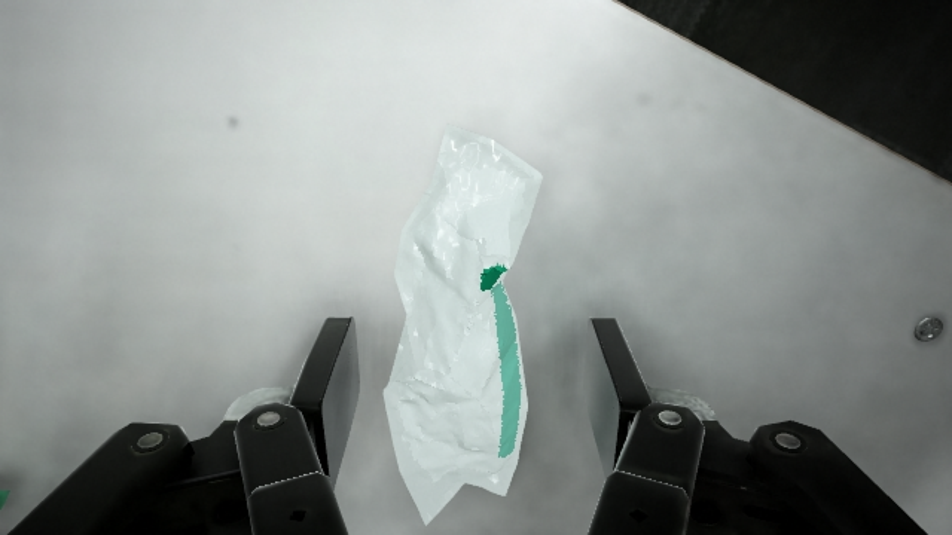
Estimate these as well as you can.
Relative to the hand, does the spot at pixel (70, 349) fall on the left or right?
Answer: Left.
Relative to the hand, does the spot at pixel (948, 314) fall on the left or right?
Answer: Right.
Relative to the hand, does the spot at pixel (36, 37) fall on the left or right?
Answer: Left.
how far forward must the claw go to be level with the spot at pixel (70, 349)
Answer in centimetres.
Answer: 0.7 centimetres.
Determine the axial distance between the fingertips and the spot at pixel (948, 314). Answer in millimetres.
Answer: 9 millimetres.
